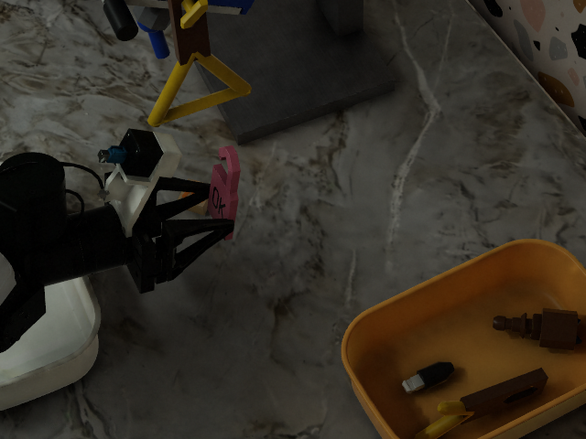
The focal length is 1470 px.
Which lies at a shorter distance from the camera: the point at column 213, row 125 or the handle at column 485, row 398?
The handle at column 485, row 398
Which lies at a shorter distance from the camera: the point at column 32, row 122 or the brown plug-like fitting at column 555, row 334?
The brown plug-like fitting at column 555, row 334
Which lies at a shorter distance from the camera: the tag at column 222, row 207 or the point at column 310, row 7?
The tag at column 222, row 207
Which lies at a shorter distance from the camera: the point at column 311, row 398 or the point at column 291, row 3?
The point at column 311, row 398
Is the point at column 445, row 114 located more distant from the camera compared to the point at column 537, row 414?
Yes
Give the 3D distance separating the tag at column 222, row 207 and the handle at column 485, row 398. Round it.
29 centimeters
